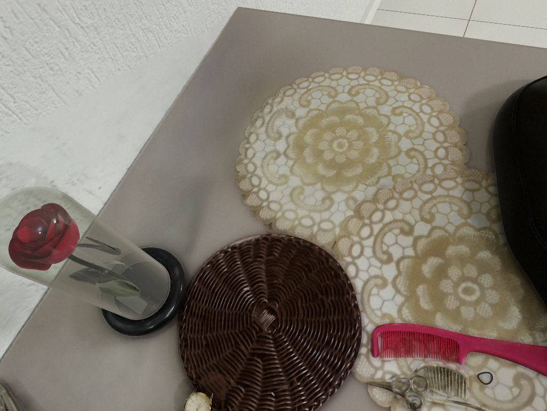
**What is the distance between the brown wicker trivet located at (260, 316) and the point at (381, 89), measured point to point?**
In the real scene, the brown wicker trivet located at (260, 316) and the point at (381, 89) are separated by 433 millimetres, point to point.

**What is the distance between the pink comb located at (516, 355) and the beige lace doily located at (396, 257), measured point to point?**
In the real scene, the pink comb located at (516, 355) and the beige lace doily located at (396, 257) are separated by 176 millimetres, point to point.

**What is the distance between the point at (459, 111) and the small silver scissors located at (396, 390), measured point to point?**
In the real scene, the point at (459, 111) and the small silver scissors located at (396, 390) are separated by 435 millimetres, point to point.

**What is the distance between the glass dome located at (176, 275) and the pale side comb located at (448, 365), measured point to point?**
In the real scene, the glass dome located at (176, 275) and the pale side comb located at (448, 365) are separated by 377 millimetres, point to point.

**What is the distance between the point at (446, 183) and the point at (380, 208), measured point to point?**
In the real scene, the point at (446, 183) and the point at (380, 208) are separated by 103 millimetres, point to point.

